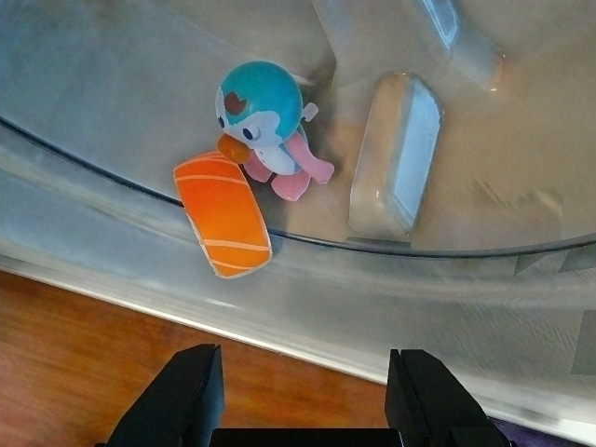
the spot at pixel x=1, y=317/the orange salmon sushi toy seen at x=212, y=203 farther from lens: the spot at pixel x=1, y=317
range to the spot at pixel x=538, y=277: 14.4 cm
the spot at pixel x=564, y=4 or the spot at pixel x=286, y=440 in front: the spot at pixel x=286, y=440
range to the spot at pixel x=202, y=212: 18.7 cm
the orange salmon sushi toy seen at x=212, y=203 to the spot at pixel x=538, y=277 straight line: 12.2 cm
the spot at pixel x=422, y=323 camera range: 18.9 cm
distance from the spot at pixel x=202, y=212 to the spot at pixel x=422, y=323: 10.1 cm
